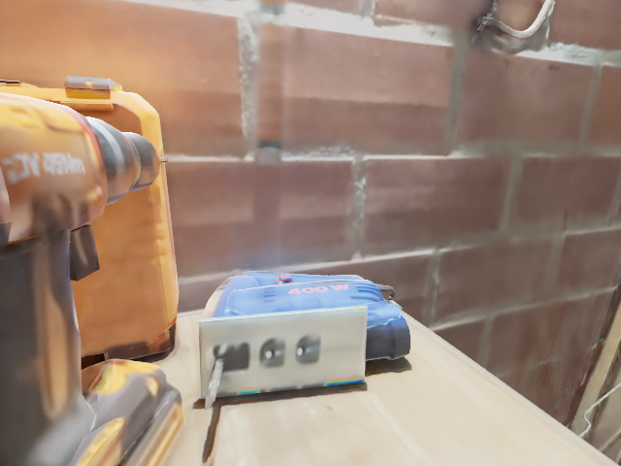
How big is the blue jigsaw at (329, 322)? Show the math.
Actual span ~ 19.3 cm
Edges: (198, 345), (401, 310)
Span in pixels = sqrt((401 - 198)**2 + (345 - 310)**2) = 206 px
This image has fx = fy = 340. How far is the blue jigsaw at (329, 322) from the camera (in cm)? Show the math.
Distance = focal length * actual span / span in pixels = 340 * 19.3 / 206 = 31.9 cm
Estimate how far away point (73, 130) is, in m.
0.161
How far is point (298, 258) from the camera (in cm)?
47.8
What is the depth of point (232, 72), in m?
0.385
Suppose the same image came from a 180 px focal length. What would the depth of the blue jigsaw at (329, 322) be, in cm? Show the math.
Distance = focal length * actual span / span in pixels = 180 * 19.3 / 206 = 16.9 cm
